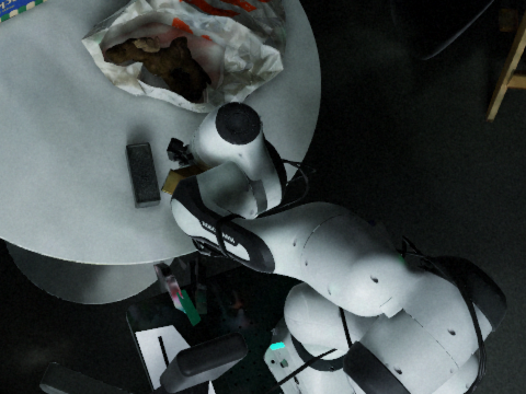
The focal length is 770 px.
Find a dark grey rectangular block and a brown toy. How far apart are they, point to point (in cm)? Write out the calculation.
Dark grey rectangular block: at (146, 195), depth ≈ 150.0 cm
Brown toy: at (179, 68), depth ≈ 161.8 cm
Difference across the image ≈ 27.2 cm
Depth difference = 161.8 - 150.0 = 11.8 cm
Straight-line distance = sqrt(difference across the image^2 + depth difference^2) = sqrt(27.2^2 + 11.8^2) = 29.6 cm
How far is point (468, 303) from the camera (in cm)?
88.7
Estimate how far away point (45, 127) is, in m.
1.541
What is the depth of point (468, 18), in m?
2.987
